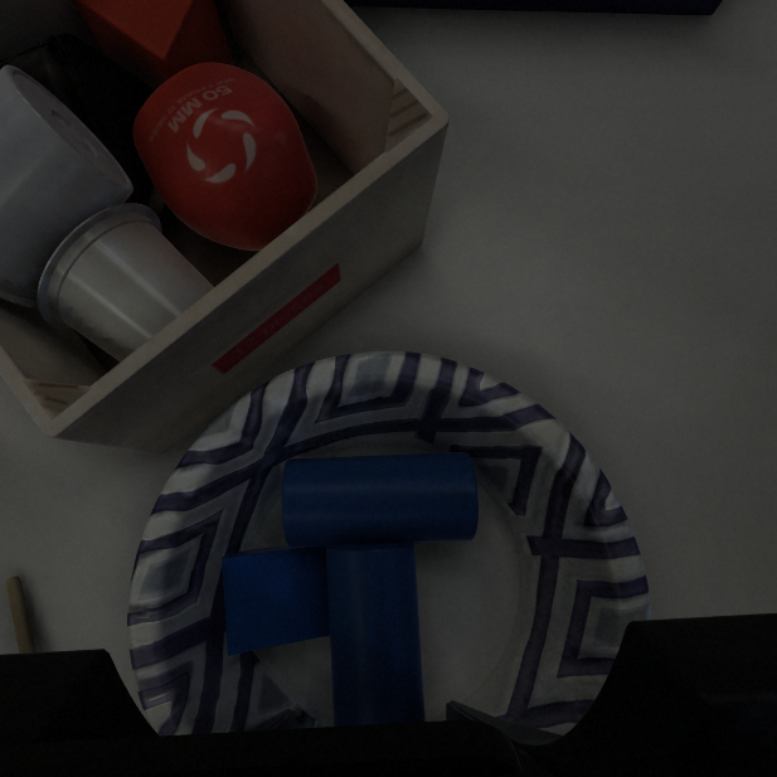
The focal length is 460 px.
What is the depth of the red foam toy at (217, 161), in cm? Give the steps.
Actual size ≈ 4.8 cm
Endpoints: (165, 203), (288, 105)
Size in pixels = √((288 − 165)² + (203 − 105)²) = 157 px
Depth = focal length × actual size ÷ size in pixels = 460 × 4.8 ÷ 157 = 14.1 cm
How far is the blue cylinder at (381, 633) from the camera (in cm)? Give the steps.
Actual size ≈ 2.8 cm
Endpoints: (330, 636), (420, 631)
Size in pixels = √((420 − 330)² + (636 − 631)²) = 90 px
Depth = focal length × actual size ÷ size in pixels = 460 × 2.8 ÷ 90 = 14.3 cm
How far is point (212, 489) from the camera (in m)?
0.14
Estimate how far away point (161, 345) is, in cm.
11.4
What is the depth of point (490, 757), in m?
0.03
